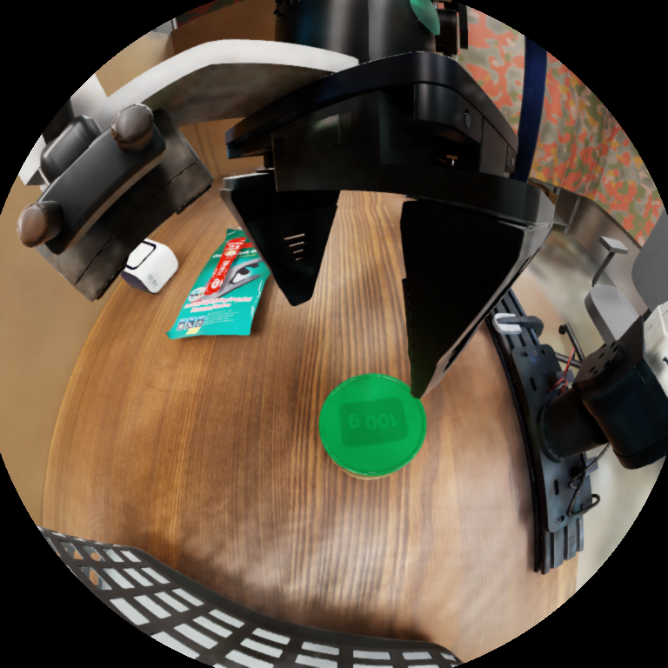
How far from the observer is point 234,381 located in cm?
25.9

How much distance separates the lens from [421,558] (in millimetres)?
137

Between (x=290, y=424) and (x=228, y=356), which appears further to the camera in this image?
(x=228, y=356)

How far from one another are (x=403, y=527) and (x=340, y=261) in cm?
35.0

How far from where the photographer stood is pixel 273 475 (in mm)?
197

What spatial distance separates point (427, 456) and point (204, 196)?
3.123 ft

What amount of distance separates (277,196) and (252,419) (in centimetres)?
20.8

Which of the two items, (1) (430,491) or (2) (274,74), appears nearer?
(2) (274,74)

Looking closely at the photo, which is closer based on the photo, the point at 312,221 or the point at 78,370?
the point at 312,221

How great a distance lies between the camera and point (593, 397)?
8.3cm

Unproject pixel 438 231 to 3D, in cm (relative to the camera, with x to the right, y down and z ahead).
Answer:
(1.6, -1.5, 3.2)

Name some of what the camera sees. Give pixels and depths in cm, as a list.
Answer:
- red sachet (230, 245): 38.9 cm

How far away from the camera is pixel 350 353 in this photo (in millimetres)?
268

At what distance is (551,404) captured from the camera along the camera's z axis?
0.158 m

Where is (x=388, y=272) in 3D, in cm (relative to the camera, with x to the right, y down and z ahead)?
(7.9, -8.9, 34.0)

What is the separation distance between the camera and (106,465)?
0.630 feet

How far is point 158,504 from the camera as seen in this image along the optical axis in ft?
0.567
